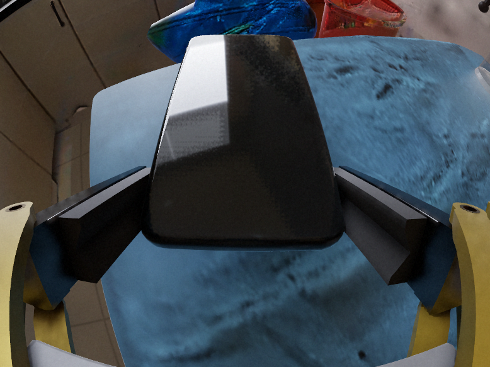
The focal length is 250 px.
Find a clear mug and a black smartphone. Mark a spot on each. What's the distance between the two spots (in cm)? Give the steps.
Clear mug: at (485, 79), depth: about 20.7 cm
Black smartphone: at (266, 176), depth: about 9.8 cm
Gap in the image plane: about 42.7 cm
Depth gap = 20.7 - 9.8 = 10.9 cm
Total distance = sqrt(gap in the image plane^2 + depth gap^2) = sqrt(42.7^2 + 10.9^2) = 44.1 cm
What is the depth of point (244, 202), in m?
0.09
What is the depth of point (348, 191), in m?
0.09
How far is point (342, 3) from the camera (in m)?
0.55
